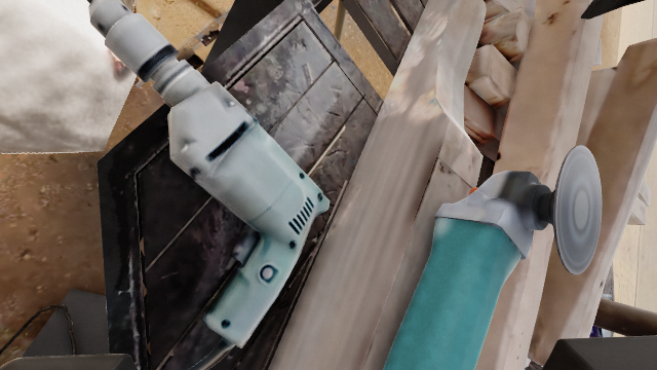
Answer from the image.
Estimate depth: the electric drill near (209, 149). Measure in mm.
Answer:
~258 mm
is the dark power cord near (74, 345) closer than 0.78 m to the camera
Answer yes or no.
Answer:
Yes
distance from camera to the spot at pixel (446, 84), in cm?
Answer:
~39.6 cm
